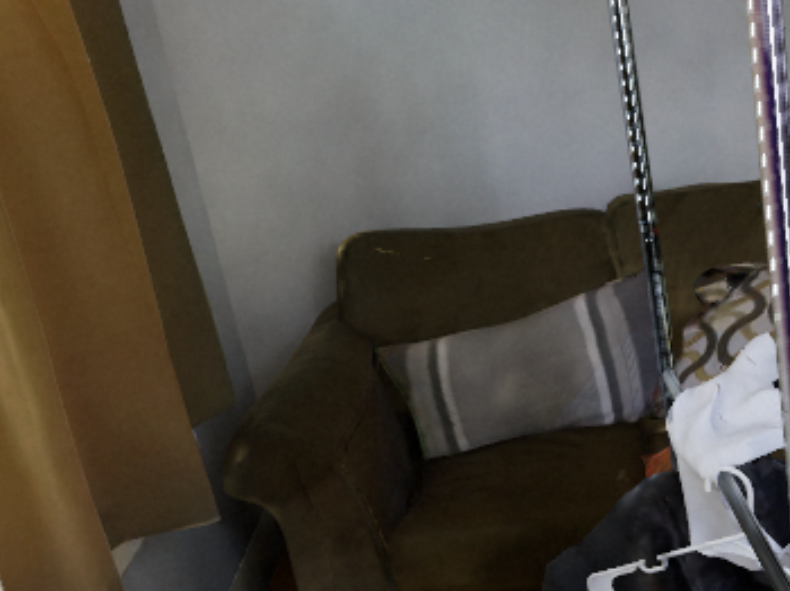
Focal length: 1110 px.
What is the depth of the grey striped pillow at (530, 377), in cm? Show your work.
True size ≈ 27.0 cm
Edge pixels: (513, 320), (546, 430)
Apparent size = √((546 − 513)² + (430 − 320)²) = 115 px
Distance = focal length × true size ÷ apparent size = 1110 × 27.0 ÷ 115 = 260.6 cm
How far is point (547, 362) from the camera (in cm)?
247.8
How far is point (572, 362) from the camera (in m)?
2.472
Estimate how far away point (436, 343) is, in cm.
259.2
